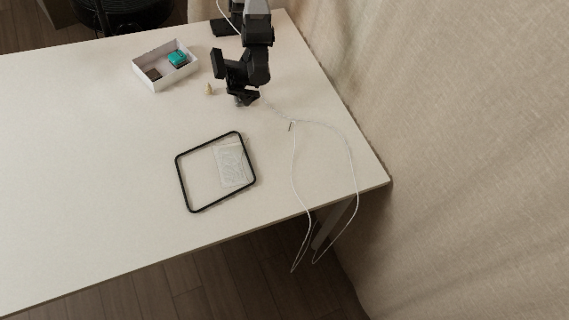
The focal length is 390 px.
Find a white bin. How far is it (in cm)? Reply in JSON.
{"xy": [149, 61], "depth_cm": 125.7}
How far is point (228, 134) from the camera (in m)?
1.160
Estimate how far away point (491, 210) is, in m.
0.863
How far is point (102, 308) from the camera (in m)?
1.557
